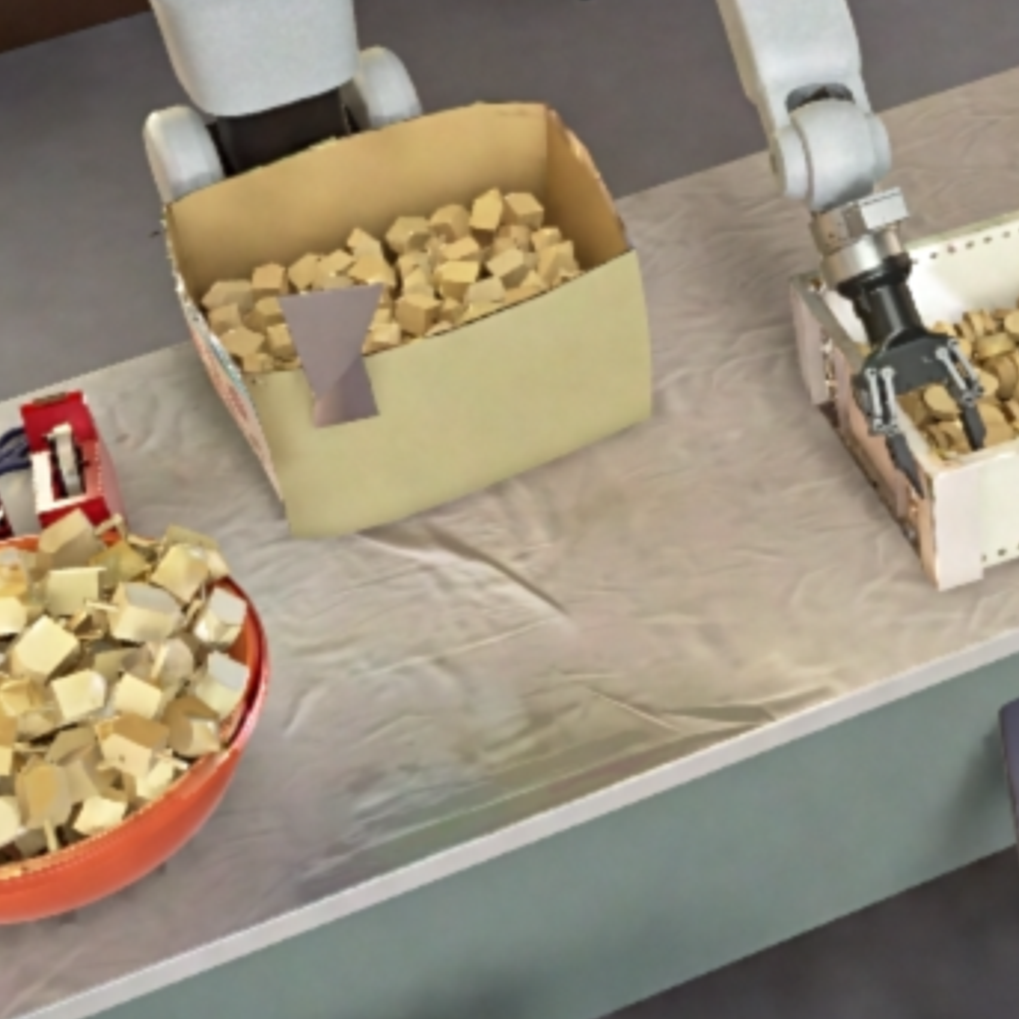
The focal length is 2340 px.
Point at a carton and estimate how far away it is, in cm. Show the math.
Pixel: (554, 369)
Edges: (215, 386), (626, 228)
Size in pixels = √((626 − 215)² + (386 − 228)²) = 440 px
True size ≈ 41.1 cm
Depth = focal length × true size ÷ size in pixels = 2340 × 41.1 ÷ 440 = 218.6 cm
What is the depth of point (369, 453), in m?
2.104
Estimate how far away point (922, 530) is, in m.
2.007
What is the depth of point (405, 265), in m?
2.342
